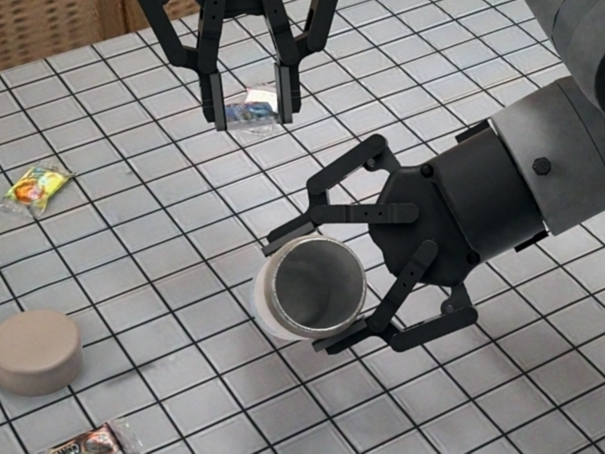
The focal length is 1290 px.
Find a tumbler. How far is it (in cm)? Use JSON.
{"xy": [286, 294], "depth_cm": 92.4}
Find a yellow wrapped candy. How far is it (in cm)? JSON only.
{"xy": [41, 182], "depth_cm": 108.0}
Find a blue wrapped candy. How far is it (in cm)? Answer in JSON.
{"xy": [237, 118], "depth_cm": 83.8}
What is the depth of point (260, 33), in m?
1.277
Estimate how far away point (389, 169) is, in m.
0.829
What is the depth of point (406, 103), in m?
1.189
